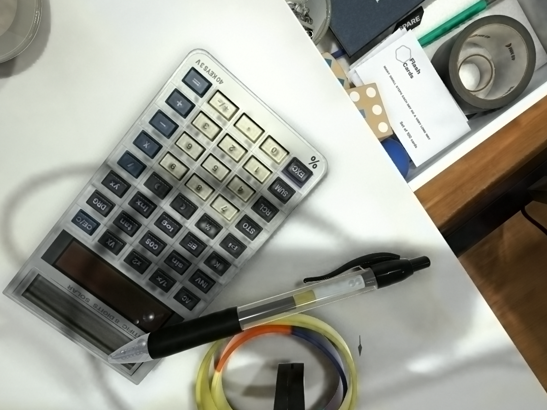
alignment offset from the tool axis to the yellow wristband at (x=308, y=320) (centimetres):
right: 1, then up: 3
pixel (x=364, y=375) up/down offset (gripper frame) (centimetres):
down: 1
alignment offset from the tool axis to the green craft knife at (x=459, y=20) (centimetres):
right: 20, then up: 25
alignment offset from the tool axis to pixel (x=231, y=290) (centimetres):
left: 3, then up: 4
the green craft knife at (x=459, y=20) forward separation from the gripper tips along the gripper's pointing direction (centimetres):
26
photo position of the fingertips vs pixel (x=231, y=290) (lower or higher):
lower
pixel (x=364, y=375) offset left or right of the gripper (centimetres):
right: 4
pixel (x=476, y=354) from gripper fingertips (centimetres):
10
